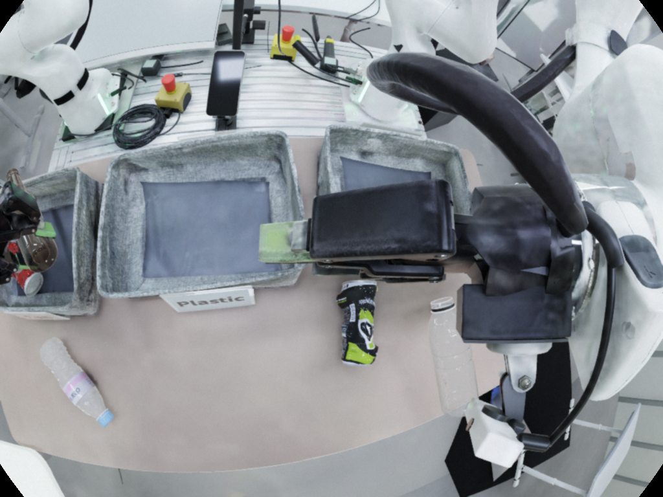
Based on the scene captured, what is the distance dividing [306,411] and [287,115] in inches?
25.87

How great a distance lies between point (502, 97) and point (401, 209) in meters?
0.05

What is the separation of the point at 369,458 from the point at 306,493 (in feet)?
1.37

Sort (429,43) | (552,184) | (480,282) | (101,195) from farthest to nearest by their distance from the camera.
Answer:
(429,43)
(101,195)
(480,282)
(552,184)

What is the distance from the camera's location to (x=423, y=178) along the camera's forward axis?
52.5cm

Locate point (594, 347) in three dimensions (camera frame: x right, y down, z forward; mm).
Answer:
(118, 44, 76)

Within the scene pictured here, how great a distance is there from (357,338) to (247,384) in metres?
0.19

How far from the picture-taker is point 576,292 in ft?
0.33

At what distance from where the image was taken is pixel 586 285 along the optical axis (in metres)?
0.09

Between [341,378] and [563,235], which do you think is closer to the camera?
[563,235]

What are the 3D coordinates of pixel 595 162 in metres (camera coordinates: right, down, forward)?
(0.201, -0.065, 0.130)

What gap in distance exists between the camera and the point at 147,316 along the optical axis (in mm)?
351

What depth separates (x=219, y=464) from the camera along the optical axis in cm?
33.3

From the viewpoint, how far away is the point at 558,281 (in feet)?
0.32

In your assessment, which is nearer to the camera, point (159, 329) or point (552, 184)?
point (552, 184)

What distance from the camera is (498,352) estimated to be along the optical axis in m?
0.12

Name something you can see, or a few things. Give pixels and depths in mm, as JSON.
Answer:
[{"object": "phone", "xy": [223, 91], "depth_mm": 482}, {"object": "clear plastic bottle", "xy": [82, 391], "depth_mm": 255}, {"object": "emergency stop button", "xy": [179, 99], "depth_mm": 509}, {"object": "brown glass bottle", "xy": [37, 248], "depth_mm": 186}, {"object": "plastic sign", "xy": [178, 299], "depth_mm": 316}]

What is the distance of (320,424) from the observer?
1.290 feet
